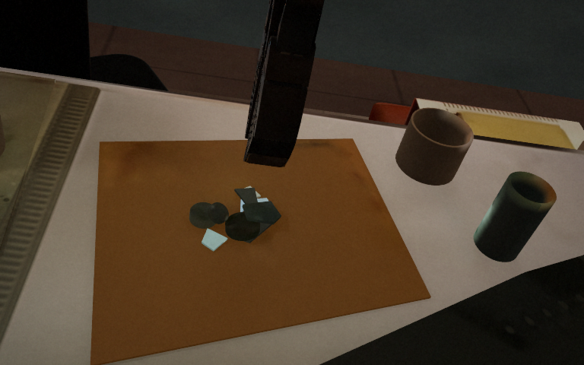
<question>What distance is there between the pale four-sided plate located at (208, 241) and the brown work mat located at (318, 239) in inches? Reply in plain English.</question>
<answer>Straight-line distance, the pale four-sided plate located at (208, 241) to the brown work mat located at (318, 239): 3.3 inches.</answer>
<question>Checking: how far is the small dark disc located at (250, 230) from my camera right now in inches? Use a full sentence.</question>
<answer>From the lens, the small dark disc located at (250, 230) is about 16.3 inches away.</answer>
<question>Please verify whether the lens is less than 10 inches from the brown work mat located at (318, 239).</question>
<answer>no</answer>
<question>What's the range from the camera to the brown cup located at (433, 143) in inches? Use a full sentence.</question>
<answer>The brown cup located at (433, 143) has a depth from the camera of 19.1 inches.</answer>
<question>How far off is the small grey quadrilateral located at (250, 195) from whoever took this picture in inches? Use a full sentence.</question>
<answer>The camera is separated from the small grey quadrilateral located at (250, 195) by 17.7 inches.</answer>
